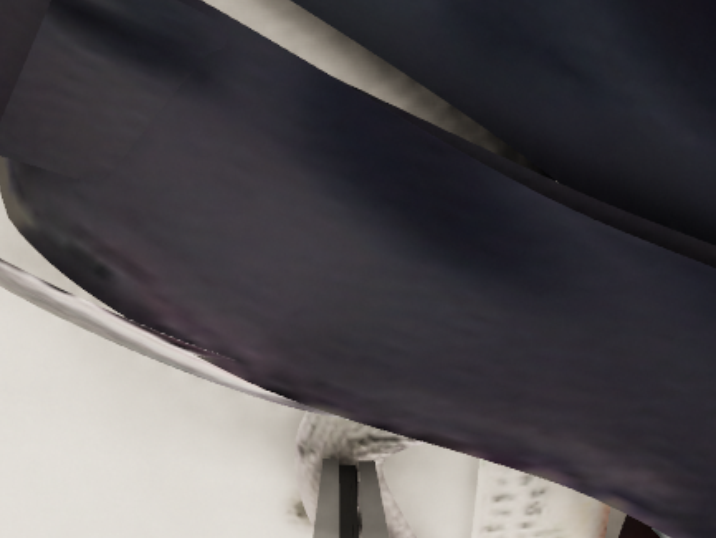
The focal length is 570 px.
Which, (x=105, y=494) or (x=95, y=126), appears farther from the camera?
(x=105, y=494)

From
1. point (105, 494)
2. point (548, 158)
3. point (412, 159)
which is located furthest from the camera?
point (105, 494)

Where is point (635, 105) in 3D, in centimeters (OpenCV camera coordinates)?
(5.1, -3.0, 10.7)

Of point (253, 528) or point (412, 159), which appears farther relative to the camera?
point (253, 528)

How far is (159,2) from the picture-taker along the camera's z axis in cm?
8.9

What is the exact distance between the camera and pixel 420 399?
0.095 meters

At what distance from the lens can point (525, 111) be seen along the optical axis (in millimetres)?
110

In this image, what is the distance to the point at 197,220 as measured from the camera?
95mm

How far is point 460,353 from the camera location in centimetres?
9.4

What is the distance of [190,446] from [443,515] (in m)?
0.071

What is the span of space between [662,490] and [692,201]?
0.054m

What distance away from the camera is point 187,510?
0.156m

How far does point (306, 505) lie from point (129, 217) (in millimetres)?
95

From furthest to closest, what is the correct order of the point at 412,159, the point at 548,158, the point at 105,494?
the point at 105,494 → the point at 548,158 → the point at 412,159

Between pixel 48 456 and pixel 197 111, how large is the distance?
0.359 feet

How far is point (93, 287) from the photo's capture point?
10.1 cm

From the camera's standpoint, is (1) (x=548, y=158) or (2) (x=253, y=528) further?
(2) (x=253, y=528)

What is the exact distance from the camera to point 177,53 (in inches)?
3.56

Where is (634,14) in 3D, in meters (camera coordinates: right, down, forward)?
(0.048, -0.044, 0.101)

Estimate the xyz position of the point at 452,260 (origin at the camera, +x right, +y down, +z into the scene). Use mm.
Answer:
(15, -1, 92)

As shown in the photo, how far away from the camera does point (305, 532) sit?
0.523 ft

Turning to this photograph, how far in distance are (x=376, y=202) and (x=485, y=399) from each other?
1.45 inches

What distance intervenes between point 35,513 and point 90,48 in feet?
0.424
